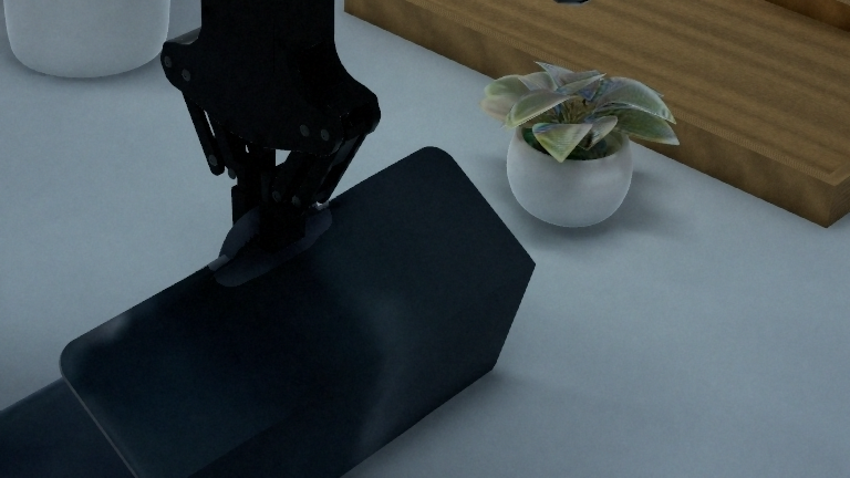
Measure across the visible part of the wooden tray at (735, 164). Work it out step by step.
True size ~ 2.6 cm
Edges: (727, 183), (747, 139)
Size in the image = sqrt((747 - 727)**2 + (183 - 139)**2) = 48 px
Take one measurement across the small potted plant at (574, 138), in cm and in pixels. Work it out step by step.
True size ~ 8.6 cm
Edges: (506, 168), (662, 101)
Size in the image = sqrt((662 - 506)**2 + (168 - 101)**2) = 170 px
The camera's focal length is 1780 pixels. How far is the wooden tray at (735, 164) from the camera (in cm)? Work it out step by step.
Depth = focal length * true size / size in the image = 1780 * 2.6 / 48 = 96.4 cm
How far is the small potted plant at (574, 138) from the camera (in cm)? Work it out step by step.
Depth = focal length * true size / size in the image = 1780 * 8.6 / 170 = 90.0 cm
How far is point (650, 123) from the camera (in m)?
0.87
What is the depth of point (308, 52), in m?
0.64
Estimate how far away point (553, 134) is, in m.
0.83
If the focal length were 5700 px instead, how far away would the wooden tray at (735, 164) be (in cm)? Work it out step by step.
Depth = focal length * true size / size in the image = 5700 * 2.6 / 48 = 308.8 cm
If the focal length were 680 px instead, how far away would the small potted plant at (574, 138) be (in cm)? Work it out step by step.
Depth = focal length * true size / size in the image = 680 * 8.6 / 170 = 34.4 cm
